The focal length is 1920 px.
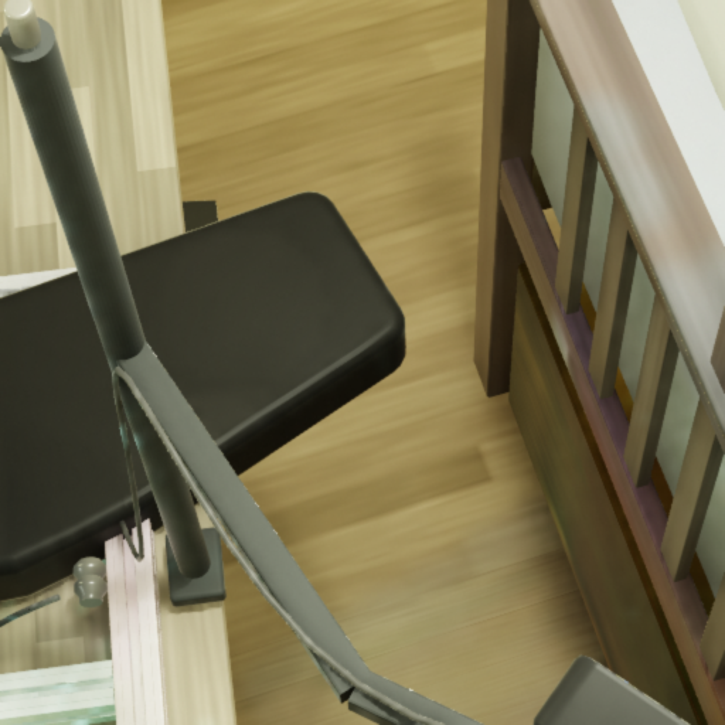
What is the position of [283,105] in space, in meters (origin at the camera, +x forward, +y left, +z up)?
(2.731, 0.112, 0.365)

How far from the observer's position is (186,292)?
1.606 m

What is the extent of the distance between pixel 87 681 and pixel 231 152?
1.329m

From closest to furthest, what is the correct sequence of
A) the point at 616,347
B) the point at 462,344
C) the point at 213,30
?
1. the point at 616,347
2. the point at 462,344
3. the point at 213,30

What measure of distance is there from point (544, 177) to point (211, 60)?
910mm

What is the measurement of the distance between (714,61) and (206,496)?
0.807 meters

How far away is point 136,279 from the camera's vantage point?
5.294 ft

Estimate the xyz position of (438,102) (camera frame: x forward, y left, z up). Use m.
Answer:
(2.723, -0.107, 0.368)

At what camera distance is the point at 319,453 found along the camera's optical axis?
97.07 inches

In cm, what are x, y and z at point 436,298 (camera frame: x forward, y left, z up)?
(256.9, -9.9, 8.6)

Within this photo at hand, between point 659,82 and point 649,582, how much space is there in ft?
1.825

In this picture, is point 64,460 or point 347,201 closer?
point 64,460

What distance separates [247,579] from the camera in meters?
2.386

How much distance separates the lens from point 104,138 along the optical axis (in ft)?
5.809

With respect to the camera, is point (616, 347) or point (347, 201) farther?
point (347, 201)

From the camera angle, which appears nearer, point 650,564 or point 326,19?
point 650,564

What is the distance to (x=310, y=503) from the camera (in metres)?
2.433

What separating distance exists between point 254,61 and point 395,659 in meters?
0.928

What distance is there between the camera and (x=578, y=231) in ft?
5.908

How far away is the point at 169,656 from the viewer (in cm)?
151.9

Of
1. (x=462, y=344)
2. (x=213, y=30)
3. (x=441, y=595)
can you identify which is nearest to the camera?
(x=441, y=595)

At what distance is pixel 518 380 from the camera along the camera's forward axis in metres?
2.384

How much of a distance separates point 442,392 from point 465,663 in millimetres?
370
